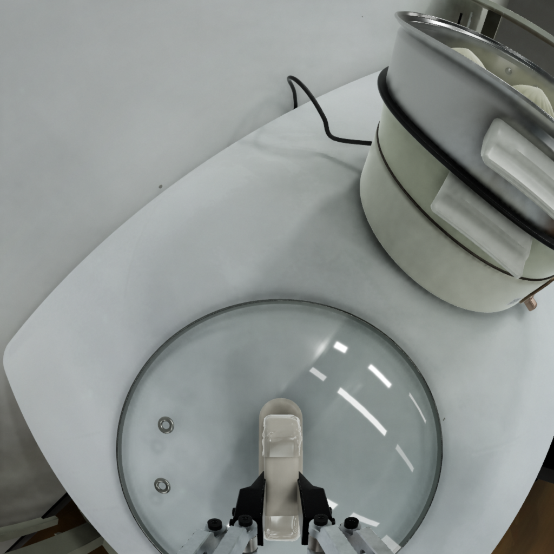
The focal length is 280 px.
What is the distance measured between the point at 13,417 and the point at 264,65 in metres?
0.718

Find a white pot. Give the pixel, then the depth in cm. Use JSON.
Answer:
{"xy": [406, 150], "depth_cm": 19.4}

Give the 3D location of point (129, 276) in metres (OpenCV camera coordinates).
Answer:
(-0.161, 0.000, 0.277)

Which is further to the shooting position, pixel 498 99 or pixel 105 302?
pixel 105 302

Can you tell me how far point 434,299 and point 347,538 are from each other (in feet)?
0.811

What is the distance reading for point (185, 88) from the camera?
0.266 m

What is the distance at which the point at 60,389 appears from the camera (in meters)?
0.218

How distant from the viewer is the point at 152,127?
0.888 ft

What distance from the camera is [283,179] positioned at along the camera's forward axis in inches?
13.31

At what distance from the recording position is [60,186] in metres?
0.221

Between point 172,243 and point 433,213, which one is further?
point 172,243

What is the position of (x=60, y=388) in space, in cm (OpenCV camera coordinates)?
(-22.8, 11.7, 21.9)

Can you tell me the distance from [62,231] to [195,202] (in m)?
0.167

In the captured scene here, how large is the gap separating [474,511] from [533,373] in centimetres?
17.0

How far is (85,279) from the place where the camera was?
27.6 cm

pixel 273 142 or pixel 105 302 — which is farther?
pixel 273 142

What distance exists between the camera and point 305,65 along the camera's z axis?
379mm

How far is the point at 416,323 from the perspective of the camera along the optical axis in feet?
0.831
